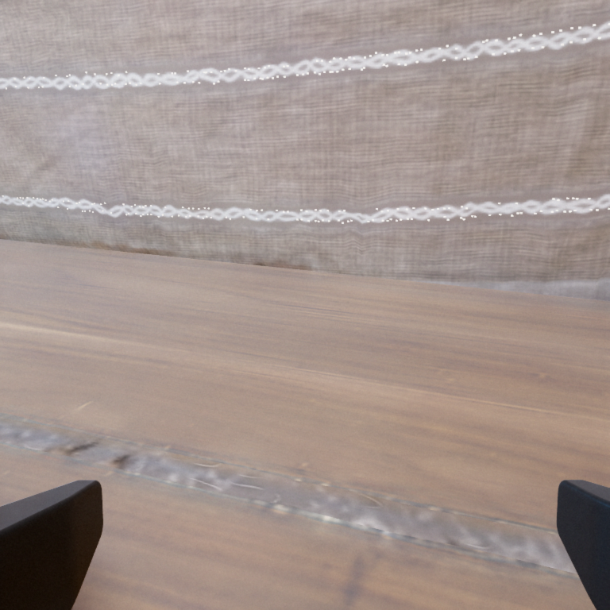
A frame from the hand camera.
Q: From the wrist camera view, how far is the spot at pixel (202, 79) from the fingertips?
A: 0.414 m
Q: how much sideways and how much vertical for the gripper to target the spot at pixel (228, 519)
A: left by 0.033 m and down by 0.053 m
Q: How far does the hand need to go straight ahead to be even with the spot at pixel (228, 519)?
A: 0.102 m
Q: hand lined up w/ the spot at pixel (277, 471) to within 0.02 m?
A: no
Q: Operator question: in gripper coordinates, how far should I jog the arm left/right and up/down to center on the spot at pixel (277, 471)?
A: left by 0.016 m and down by 0.046 m
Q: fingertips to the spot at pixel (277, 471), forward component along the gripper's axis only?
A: 0.129 m
